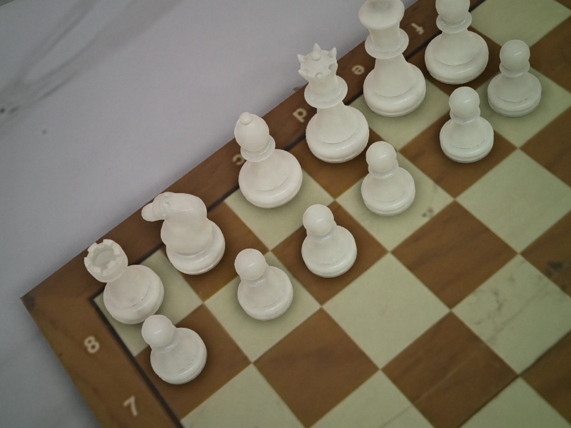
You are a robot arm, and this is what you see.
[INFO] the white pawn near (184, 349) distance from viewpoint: 230 millimeters
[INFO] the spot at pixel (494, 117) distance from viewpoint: 259 millimeters
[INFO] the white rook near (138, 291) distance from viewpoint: 243 millimeters
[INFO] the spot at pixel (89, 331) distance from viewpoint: 250 millimeters
